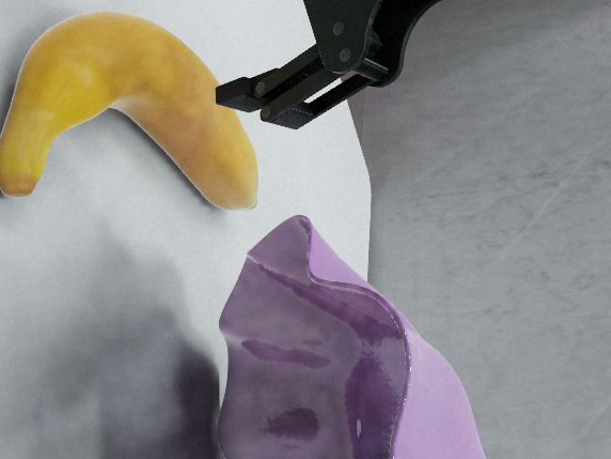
The z-distance from the camera to the yellow banana at column 150, row 59 is 25.0 cm.
Looking through the camera, the point at column 262, row 404 is about 33.9 cm away.
From the viewpoint of this photo, the point at column 414, row 285 is 79.7 cm away.
Looking through the camera, the point at column 554, row 303 is about 72.7 cm away.
The depth at the point at column 452, row 364 is 71.1 cm.
In this image, the depth of the point at column 546, row 33 is roughly 106.7 cm.
